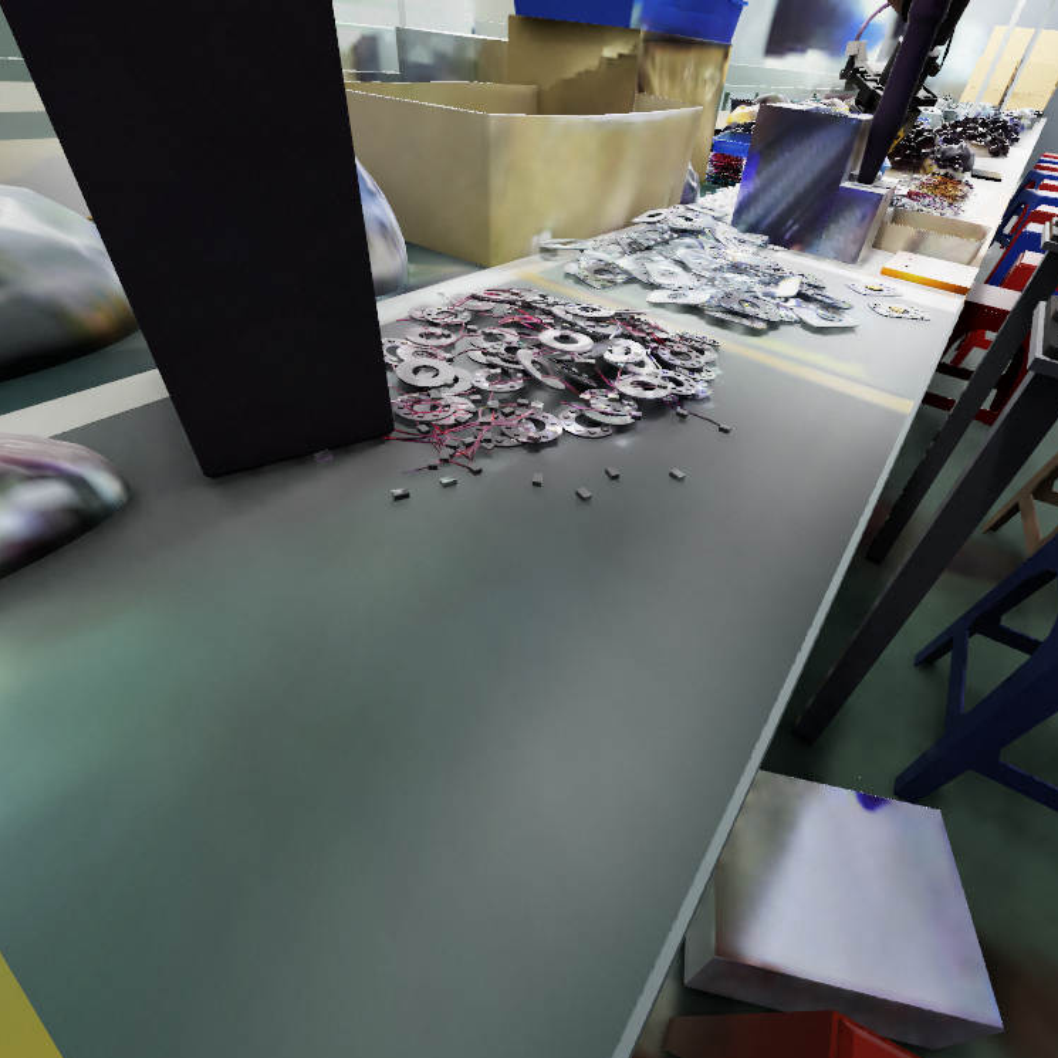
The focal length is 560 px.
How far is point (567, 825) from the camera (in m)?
0.182
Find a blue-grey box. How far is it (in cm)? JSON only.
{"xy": [798, 151], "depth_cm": 69.6}
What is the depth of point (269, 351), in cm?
26.9
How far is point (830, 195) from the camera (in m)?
0.704
